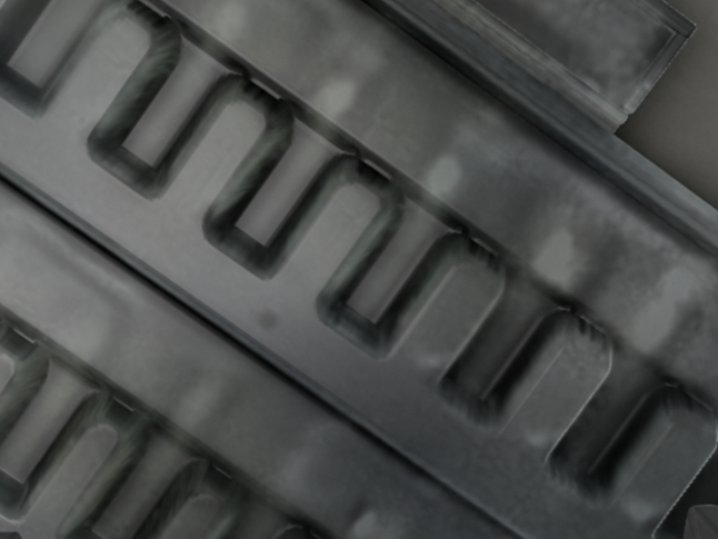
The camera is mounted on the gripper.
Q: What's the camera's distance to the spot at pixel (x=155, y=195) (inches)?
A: 6.8 inches
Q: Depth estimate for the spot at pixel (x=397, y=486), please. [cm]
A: 18.2 centimetres
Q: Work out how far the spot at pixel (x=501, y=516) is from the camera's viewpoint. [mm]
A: 179 millimetres
